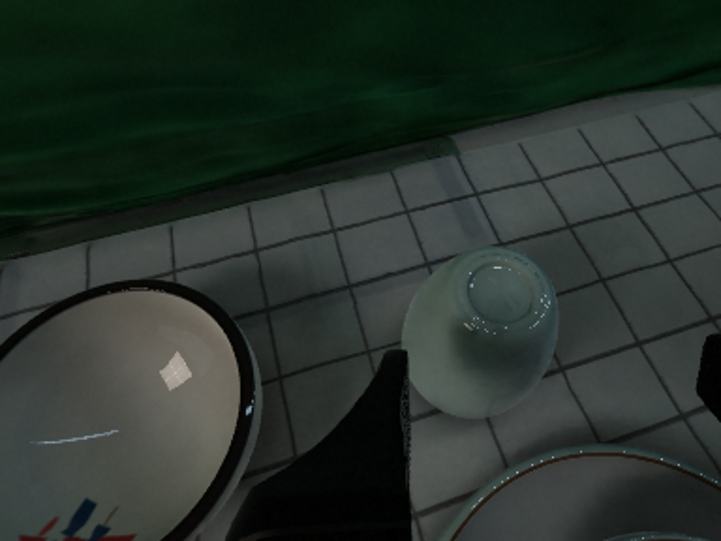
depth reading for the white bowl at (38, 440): 185 mm
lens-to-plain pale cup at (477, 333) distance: 139 mm
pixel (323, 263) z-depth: 237 mm
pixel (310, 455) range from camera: 66 mm
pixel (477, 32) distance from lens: 232 mm
